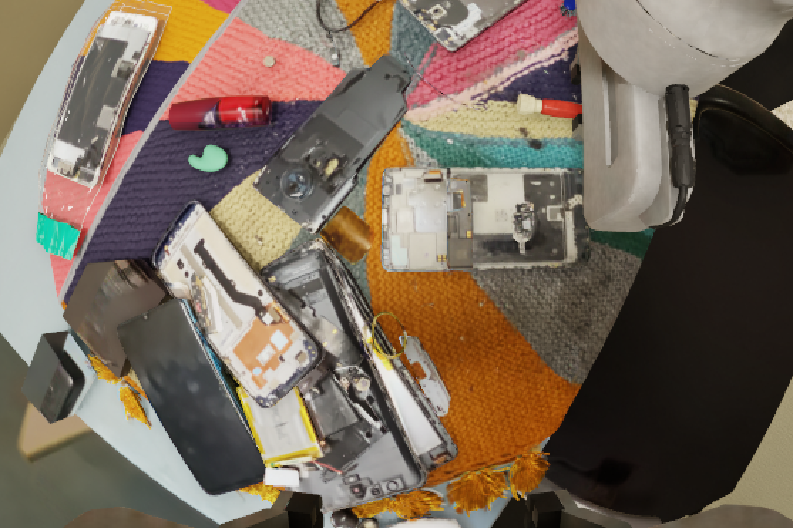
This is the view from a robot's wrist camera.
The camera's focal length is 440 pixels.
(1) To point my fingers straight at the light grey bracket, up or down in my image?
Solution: up
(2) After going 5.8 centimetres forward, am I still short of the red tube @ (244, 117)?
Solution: yep
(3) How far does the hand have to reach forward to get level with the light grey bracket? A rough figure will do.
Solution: 16 centimetres
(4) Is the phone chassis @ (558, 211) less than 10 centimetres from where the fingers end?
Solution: nope
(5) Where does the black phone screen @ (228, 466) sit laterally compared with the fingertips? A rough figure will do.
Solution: 15 centimetres to the left
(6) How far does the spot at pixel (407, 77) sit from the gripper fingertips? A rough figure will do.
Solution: 29 centimetres
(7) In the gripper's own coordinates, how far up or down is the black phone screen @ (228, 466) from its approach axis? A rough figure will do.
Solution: 7 centimetres down
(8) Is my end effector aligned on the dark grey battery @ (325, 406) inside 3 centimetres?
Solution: nope
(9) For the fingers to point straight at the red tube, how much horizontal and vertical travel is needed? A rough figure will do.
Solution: 13 centimetres to the left, 20 centimetres up
